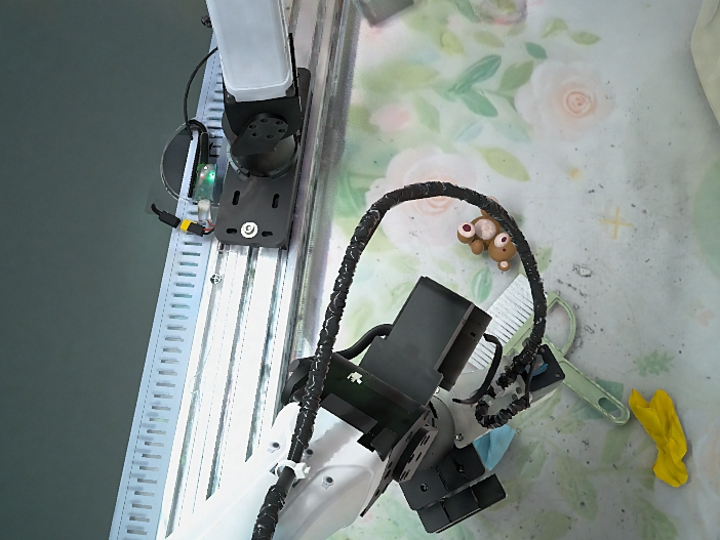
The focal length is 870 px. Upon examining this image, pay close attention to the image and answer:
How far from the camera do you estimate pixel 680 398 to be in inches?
30.07

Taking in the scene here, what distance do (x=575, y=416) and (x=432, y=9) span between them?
1.516 feet

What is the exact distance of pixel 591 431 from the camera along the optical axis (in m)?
0.760

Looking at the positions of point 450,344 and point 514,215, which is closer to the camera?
point 450,344

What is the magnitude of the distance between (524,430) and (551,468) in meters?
0.039

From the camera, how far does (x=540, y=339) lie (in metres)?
0.611

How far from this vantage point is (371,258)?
0.839 metres

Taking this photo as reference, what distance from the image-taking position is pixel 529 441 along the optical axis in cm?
76.2

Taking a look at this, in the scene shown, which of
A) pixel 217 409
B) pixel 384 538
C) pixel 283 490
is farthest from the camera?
pixel 217 409

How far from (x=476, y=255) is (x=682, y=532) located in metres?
0.299

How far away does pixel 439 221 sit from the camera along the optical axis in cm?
84.7

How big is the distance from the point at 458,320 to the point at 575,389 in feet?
0.876

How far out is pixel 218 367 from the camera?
2.673 ft

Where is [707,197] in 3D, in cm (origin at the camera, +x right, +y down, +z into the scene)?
(33.2, -7.0, 83.2)

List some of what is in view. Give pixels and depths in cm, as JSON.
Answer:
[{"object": "yellow paper scrap", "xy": [661, 430], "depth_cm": 74.2}]

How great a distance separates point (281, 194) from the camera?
84.4cm

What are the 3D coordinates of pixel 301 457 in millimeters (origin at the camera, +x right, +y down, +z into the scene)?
(-29, 93, 429)
